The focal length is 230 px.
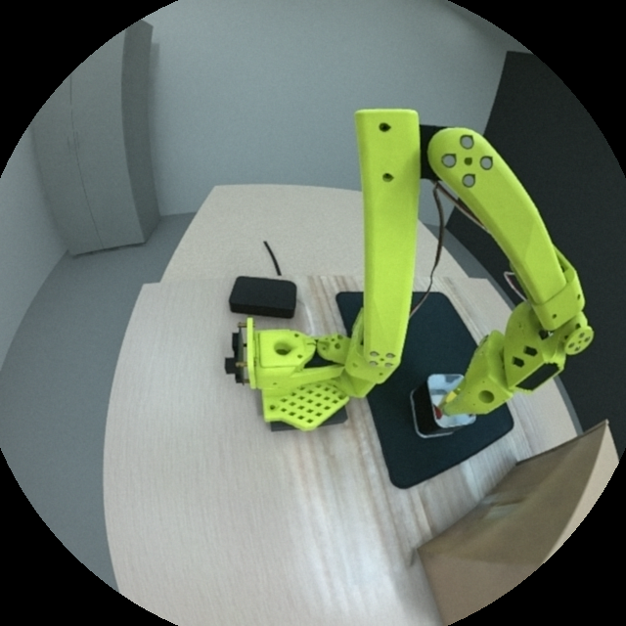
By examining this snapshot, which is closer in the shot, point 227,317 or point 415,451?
point 415,451

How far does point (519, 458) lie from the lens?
20.3 cm

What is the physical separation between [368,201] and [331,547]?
272mm

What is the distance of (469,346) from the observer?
0.33 m

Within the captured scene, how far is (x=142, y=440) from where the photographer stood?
0.581 ft

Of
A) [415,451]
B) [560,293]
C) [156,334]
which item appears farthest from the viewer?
[156,334]

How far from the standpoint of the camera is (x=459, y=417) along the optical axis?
232 millimetres

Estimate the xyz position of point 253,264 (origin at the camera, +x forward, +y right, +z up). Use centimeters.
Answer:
(45.8, -12.0, 9.8)

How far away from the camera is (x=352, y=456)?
0.689 ft

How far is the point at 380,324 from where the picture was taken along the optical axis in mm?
119

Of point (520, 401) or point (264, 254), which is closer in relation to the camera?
point (520, 401)

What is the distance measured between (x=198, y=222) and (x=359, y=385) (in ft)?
1.92

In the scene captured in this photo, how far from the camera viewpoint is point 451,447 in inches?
8.57

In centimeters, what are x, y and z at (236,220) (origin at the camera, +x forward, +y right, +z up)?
(57.5, -20.6, 24.8)

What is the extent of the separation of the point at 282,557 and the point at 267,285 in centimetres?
33.1

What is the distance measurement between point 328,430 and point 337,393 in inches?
1.71

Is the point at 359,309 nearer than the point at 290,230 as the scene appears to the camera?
Yes

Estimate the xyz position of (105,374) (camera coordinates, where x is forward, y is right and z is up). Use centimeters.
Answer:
(84.3, -106.7, -31.4)

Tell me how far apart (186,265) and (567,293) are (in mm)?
543

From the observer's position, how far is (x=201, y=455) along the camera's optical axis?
186 millimetres

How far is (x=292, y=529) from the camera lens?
0.15 m

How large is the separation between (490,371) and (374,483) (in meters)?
0.16

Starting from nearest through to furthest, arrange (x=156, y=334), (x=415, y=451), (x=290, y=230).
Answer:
(x=415, y=451) → (x=156, y=334) → (x=290, y=230)
